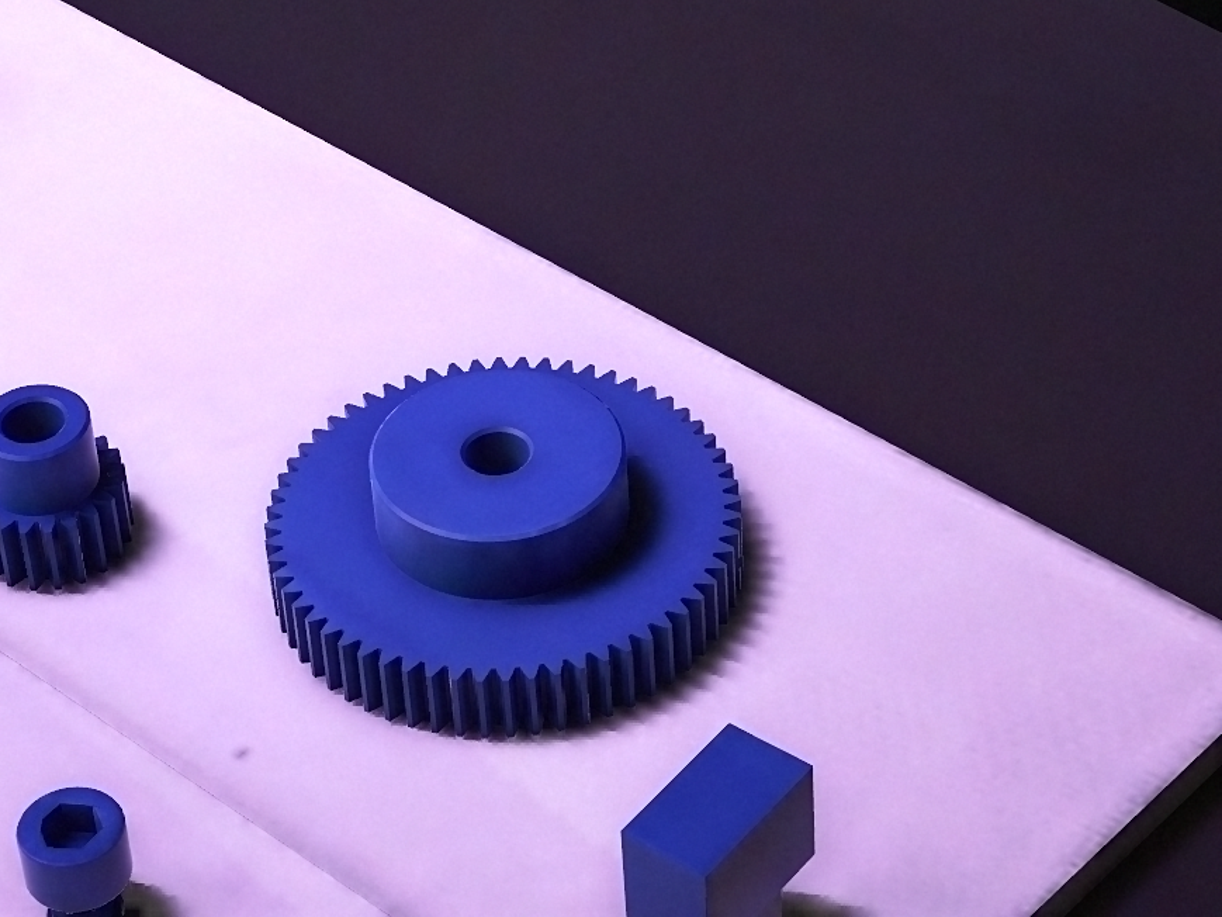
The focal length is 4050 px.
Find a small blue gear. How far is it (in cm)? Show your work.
Location: (73, 487)
Edge pixels: (24, 385), (63, 583)
Size in the image = √((63 - 24)² + (583 - 385)²) = 202 px
Real size ≈ 2.7 cm
Distance from the camera = focal length · real size / size in the image = 4050 · 2.7 / 202 = 54.1 cm
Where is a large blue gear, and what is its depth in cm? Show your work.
Location: (566, 519)
Edge pixels: (265, 547), (742, 547)
Size in the image = 742 - 265 = 477 px
Real size ≈ 6.2 cm
Distance from the camera = focal length · real size / size in the image = 4050 · 6.2 / 477 = 52.6 cm
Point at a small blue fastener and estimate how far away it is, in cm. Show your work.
Location: (72, 872)
Edge pixels: (21, 864), (129, 846)
Size in the image = √((129 - 21)² + (864 - 846)²) = 109 px
Real size ≈ 1.2 cm
Distance from the camera = focal length · real size / size in the image = 4050 · 1.2 / 109 = 44.6 cm
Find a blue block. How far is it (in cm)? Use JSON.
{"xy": [726, 798], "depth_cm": 46.3}
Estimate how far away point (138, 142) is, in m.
0.613
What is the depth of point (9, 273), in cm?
59.0
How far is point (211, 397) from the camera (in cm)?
56.6
